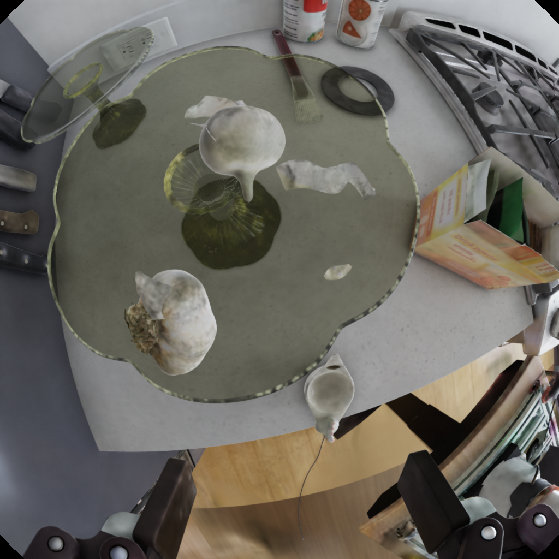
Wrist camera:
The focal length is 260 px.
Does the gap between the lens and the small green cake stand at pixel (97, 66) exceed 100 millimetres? yes
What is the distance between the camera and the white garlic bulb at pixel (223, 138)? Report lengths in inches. around 4.8 inches
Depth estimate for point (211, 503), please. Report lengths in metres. around 1.039 metres
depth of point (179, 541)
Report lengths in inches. around 1.9 inches
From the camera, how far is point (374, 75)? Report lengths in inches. around 12.1 inches
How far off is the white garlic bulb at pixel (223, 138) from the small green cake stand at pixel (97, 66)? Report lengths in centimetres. around 29.0 centimetres
